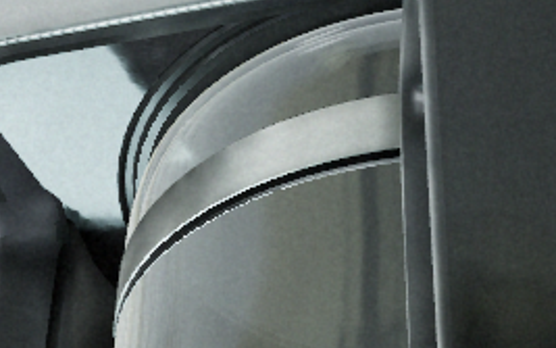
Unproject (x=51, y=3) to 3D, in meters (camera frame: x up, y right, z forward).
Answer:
(0.034, -0.045, 0.266)

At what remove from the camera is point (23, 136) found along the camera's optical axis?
0.957 ft

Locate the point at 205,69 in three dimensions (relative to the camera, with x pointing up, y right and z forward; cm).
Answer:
(2.1, -1.5, 27.2)

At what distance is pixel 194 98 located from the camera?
0.279 meters

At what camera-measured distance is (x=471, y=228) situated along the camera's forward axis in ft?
0.491

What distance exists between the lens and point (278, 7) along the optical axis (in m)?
0.254

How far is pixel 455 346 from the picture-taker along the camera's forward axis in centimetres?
14.2

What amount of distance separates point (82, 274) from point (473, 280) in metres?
0.185

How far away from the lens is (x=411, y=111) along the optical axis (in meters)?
0.224

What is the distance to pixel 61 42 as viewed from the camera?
0.864 feet

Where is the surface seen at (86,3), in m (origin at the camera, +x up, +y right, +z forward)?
(0.033, -0.037, 0.263)

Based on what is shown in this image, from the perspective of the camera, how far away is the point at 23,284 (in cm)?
30.3

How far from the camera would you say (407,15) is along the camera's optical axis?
0.209m

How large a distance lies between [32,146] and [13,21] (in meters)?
0.038
